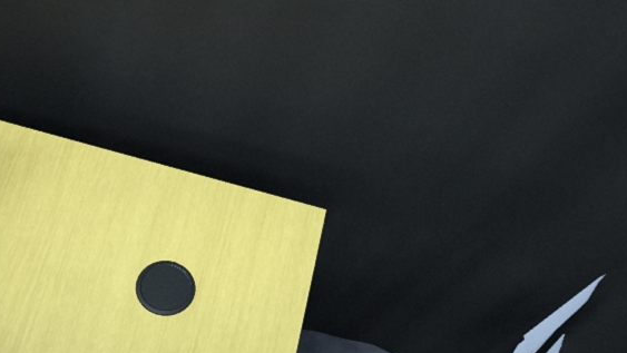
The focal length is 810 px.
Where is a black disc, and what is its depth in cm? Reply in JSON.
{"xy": [172, 294], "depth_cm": 83.6}
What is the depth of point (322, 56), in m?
0.865
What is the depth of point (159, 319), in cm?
82.6
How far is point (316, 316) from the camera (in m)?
1.563
